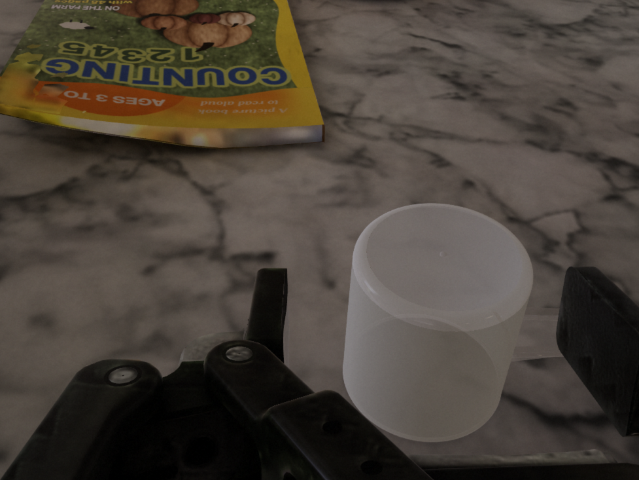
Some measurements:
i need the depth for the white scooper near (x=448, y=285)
6.3 inches
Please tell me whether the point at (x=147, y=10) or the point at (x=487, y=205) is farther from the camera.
the point at (x=147, y=10)
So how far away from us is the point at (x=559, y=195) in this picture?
10.5 inches
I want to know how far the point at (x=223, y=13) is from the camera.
14.3 inches
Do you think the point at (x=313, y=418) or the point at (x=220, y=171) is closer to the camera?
the point at (x=313, y=418)
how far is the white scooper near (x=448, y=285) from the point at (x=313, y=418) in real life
3.1 inches
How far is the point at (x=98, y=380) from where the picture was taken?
4.2 inches
